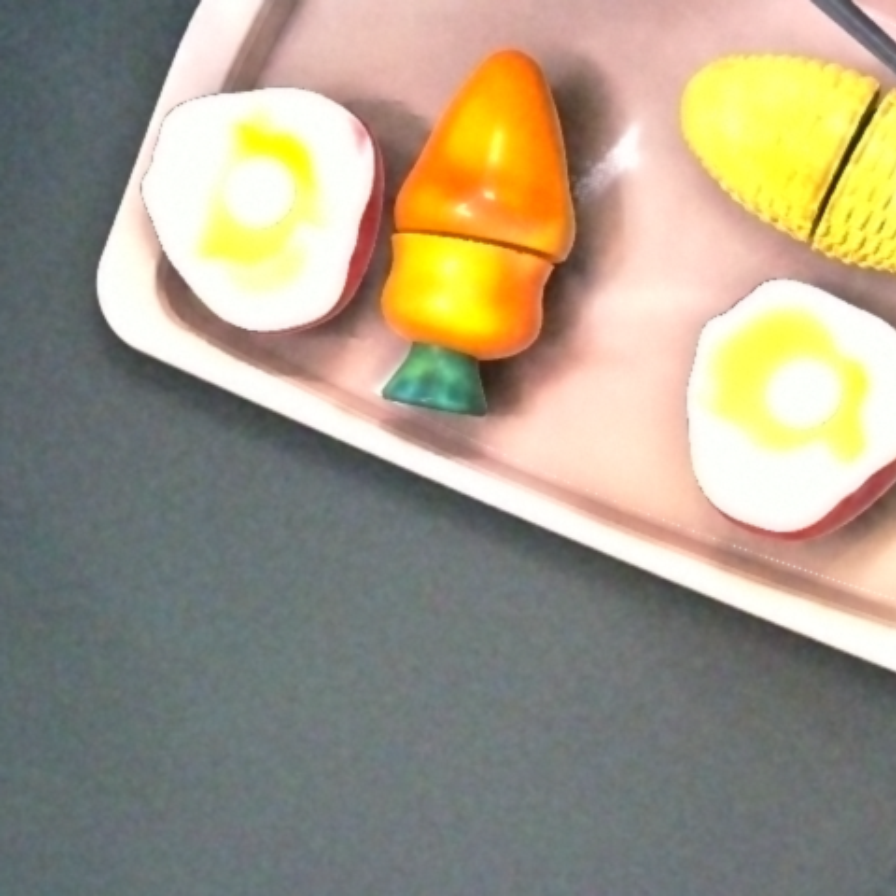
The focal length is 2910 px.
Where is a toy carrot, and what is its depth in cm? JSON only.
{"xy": [441, 320], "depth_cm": 60.9}
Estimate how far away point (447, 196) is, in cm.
60.9
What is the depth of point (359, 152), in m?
0.62
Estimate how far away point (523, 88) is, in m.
0.62
